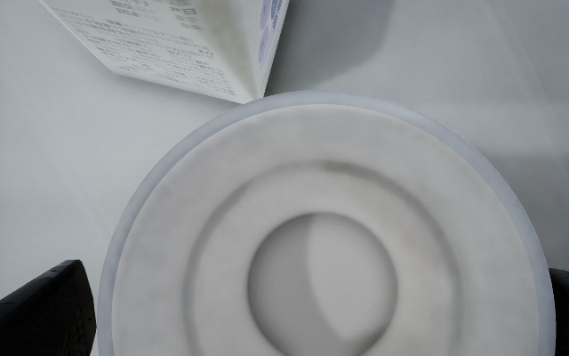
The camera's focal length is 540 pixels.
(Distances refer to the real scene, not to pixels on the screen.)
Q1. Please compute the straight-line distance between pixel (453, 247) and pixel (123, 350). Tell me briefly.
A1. Looks like 6.8 centimetres.

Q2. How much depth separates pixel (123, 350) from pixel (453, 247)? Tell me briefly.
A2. by 2.3 centimetres

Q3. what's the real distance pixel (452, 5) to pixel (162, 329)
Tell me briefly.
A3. About 14.4 centimetres apart.

